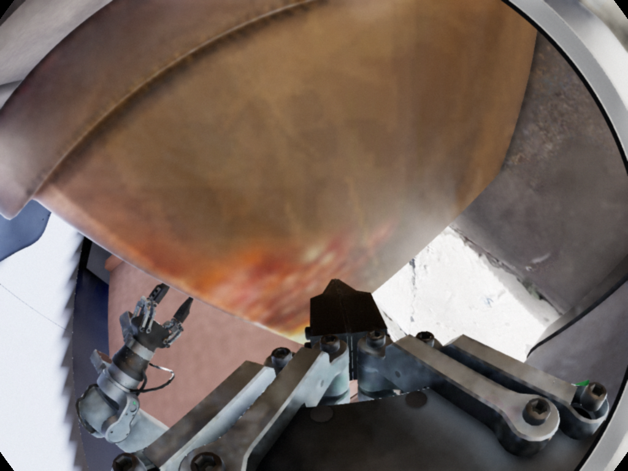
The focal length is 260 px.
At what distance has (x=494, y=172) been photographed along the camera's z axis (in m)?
0.28

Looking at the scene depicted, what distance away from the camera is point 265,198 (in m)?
0.10

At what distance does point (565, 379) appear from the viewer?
0.12m

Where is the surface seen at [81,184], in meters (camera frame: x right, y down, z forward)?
(-0.062, -0.014, 0.050)

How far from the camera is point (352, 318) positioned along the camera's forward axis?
0.270ft

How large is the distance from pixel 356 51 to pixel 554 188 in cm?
33.4

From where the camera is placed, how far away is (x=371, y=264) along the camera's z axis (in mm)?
209

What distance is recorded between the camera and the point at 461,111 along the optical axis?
0.14m

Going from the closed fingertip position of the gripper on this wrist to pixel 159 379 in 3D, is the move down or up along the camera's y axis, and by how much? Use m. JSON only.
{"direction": "down", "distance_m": 0.967}

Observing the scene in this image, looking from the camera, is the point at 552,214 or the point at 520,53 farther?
the point at 552,214

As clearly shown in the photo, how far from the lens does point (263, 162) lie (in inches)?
3.35

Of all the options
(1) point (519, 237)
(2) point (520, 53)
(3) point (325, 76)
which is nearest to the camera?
(3) point (325, 76)

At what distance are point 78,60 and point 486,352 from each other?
0.10 metres

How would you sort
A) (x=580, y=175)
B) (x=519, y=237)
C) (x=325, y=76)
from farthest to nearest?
(x=519, y=237)
(x=580, y=175)
(x=325, y=76)

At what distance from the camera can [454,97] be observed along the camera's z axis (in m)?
0.12

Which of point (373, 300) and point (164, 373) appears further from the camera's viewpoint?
point (164, 373)

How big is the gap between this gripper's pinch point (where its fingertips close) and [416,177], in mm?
85

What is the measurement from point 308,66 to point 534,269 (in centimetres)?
47.1

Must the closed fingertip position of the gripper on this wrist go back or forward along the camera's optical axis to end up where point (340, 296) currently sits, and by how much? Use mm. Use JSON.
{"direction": "back", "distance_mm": 38}

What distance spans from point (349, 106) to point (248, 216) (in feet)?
0.19

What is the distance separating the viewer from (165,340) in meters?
0.40

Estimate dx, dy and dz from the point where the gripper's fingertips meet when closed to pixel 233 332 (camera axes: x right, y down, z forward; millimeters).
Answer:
(-507, 578, 1366)

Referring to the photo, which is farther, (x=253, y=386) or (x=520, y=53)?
(x=520, y=53)

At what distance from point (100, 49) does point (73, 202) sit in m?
0.04

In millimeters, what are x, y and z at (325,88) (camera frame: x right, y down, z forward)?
(4, -49, 79)

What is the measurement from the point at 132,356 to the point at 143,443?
0.21 meters

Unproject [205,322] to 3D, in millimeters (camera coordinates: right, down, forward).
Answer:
(-736, 587, 1608)
